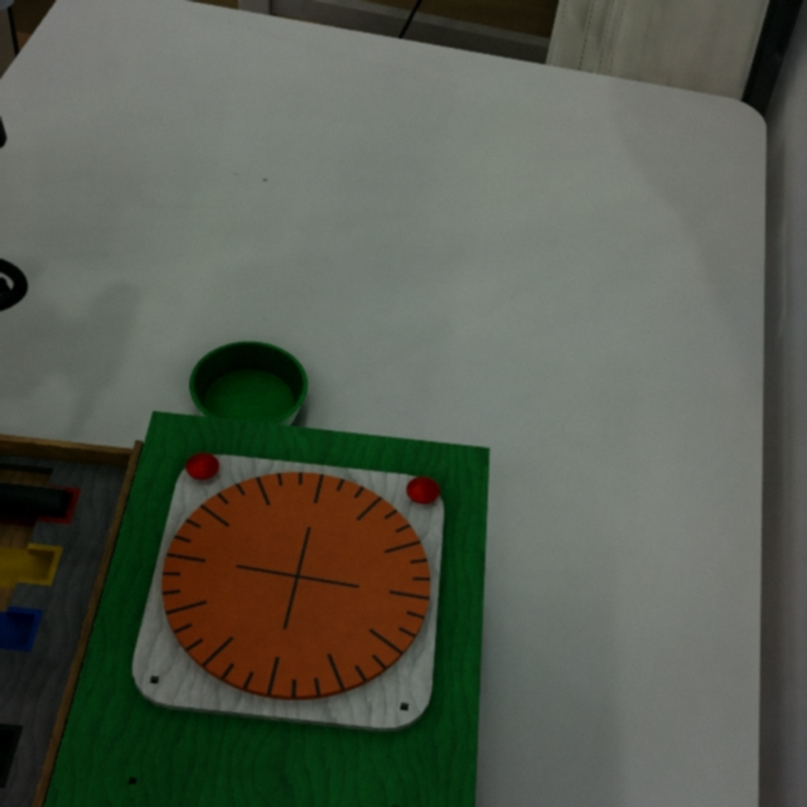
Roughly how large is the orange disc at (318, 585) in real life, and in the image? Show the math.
Physical size ~ 11.9 cm
Edges: (161, 585), (429, 585)
Size in pixels = 429 - 161 = 268 px
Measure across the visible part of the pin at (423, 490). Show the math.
Physical size ~ 1.6 cm
Edges: (406, 490), (440, 490)
Size in pixels = 440 - 406 = 34 px
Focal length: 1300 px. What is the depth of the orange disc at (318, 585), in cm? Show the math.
Distance = focal length * physical size / size in pixels = 1300 * 11.9 / 268 = 57.7 cm
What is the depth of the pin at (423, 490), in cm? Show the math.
Distance = focal length * physical size / size in pixels = 1300 * 1.6 / 34 = 61.2 cm
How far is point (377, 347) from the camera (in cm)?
85.1
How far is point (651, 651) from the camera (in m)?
0.713
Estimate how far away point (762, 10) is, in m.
1.035
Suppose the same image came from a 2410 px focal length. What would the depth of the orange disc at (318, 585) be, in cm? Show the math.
Distance = focal length * physical size / size in pixels = 2410 * 11.9 / 268 = 107.0 cm
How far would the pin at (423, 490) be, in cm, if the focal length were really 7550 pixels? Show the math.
Distance = focal length * physical size / size in pixels = 7550 * 1.6 / 34 = 355.3 cm
